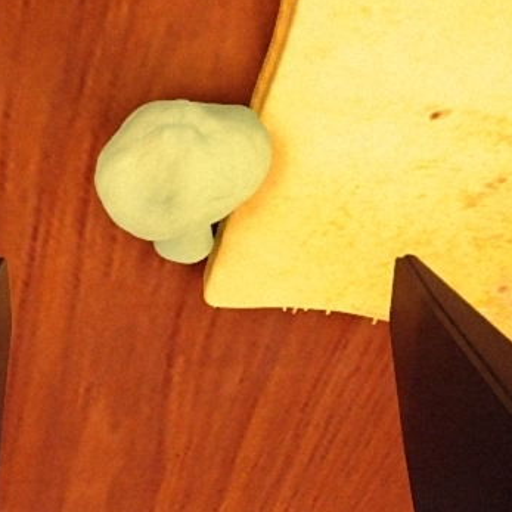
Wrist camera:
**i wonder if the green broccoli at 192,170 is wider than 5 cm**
No.

